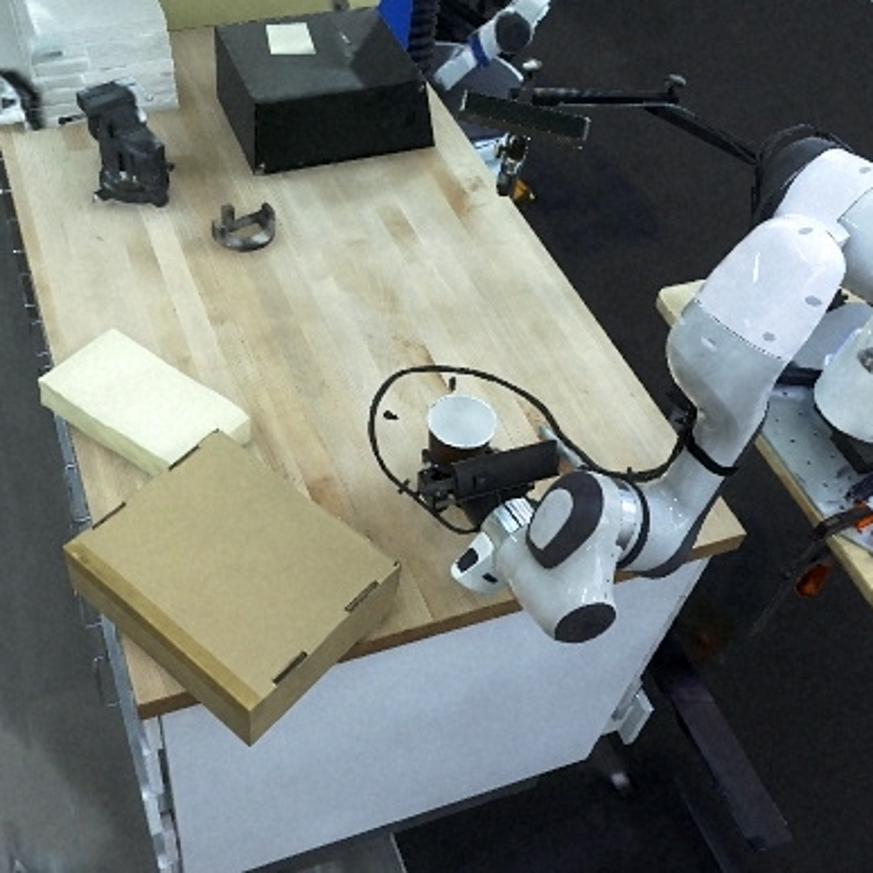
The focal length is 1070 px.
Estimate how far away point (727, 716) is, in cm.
219.2
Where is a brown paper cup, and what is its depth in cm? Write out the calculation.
Location: (456, 429)
Opposite edges: (428, 438), (496, 414)
Size in the image = sqrt((496 - 428)**2 + (438 - 414)**2) = 72 px
True size ~ 9.2 cm
Depth = focal length * true size / size in the image = 1070 * 9.2 / 72 = 136.7 cm
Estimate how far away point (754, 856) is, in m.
2.009
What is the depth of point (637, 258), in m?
3.125
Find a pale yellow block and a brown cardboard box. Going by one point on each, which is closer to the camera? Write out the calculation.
Pale yellow block: pixel (136, 425), depth ~ 140.2 cm
Brown cardboard box: pixel (161, 574), depth ~ 121.7 cm
Depths: 121.7 < 140.2
Closer to the camera: brown cardboard box
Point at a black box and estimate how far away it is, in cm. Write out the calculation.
Location: (310, 84)
Opposite edges: (220, 103), (423, 74)
Size in the image = sqrt((423 - 220)**2 + (103 - 74)**2) = 205 px
True size ~ 37.2 cm
Depth = focal length * true size / size in the image = 1070 * 37.2 / 205 = 194.2 cm
